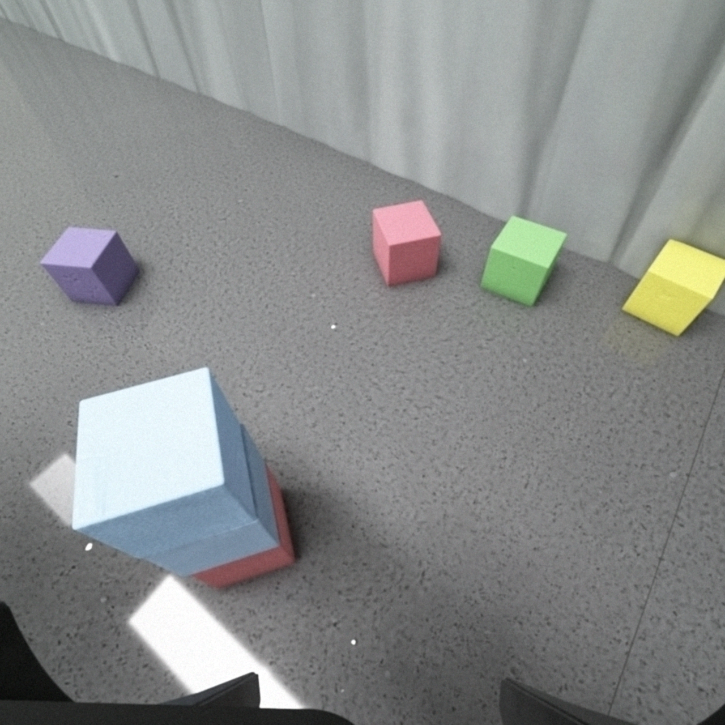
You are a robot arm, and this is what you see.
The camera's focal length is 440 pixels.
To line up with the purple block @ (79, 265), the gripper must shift left.
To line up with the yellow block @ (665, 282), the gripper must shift right.
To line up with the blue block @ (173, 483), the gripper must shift left.
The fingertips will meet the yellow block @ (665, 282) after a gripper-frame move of 247 mm right, 104 mm up and 287 mm forward.
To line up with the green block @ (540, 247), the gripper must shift right.
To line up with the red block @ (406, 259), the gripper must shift right.
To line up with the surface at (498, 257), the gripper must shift right.
